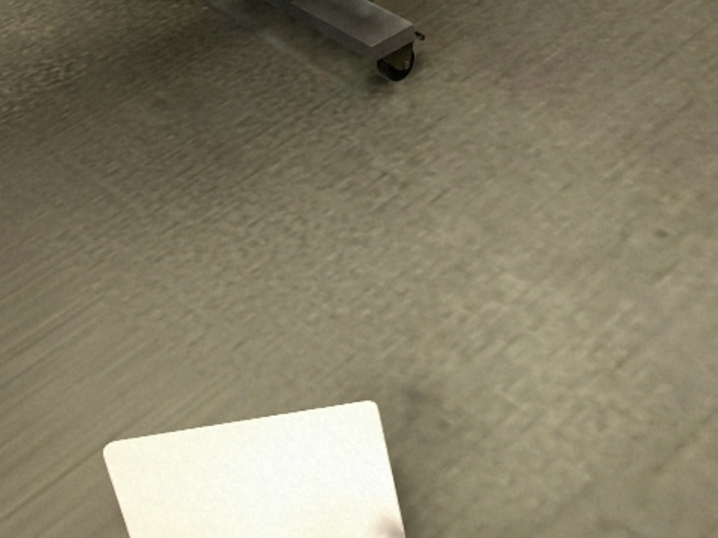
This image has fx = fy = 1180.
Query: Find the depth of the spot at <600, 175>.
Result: approximately 1309 millimeters
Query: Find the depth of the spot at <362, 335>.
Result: approximately 1175 millimeters
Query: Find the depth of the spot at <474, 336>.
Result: approximately 1150 millimeters
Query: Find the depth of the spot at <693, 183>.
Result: approximately 1275 millimeters
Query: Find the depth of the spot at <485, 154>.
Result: approximately 1371 millimeters
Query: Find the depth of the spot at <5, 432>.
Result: approximately 1149 millimeters
